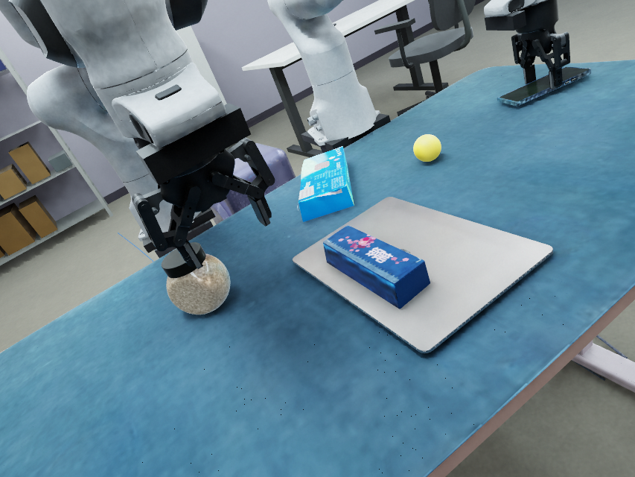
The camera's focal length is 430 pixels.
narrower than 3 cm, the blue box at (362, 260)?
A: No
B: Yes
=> A
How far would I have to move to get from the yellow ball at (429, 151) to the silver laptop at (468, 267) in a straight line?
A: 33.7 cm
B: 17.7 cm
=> A
